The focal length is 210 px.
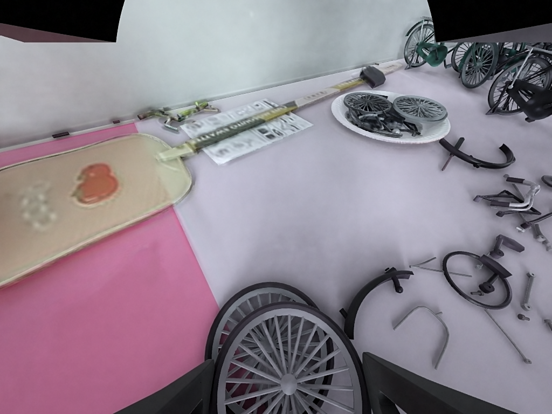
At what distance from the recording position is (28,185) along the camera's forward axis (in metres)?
0.194

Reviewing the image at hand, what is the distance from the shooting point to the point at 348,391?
0.344ft

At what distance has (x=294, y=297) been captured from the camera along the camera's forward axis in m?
0.131

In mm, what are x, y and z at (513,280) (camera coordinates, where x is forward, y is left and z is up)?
(143, -163, -50)

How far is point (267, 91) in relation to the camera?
0.347m

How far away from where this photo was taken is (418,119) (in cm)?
26.0

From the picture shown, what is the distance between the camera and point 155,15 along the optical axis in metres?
0.234

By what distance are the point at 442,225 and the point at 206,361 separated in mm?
194

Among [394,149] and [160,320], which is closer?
[160,320]

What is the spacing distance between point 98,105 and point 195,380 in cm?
32.4

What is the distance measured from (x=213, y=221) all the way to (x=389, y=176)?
0.177m

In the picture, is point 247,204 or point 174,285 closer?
point 174,285

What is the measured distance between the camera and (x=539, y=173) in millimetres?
218

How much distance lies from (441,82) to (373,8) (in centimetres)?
18.1

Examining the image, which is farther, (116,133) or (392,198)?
(116,133)

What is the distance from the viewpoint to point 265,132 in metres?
0.260

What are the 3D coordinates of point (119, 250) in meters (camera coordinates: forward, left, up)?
(0.154, 0.115, -0.032)
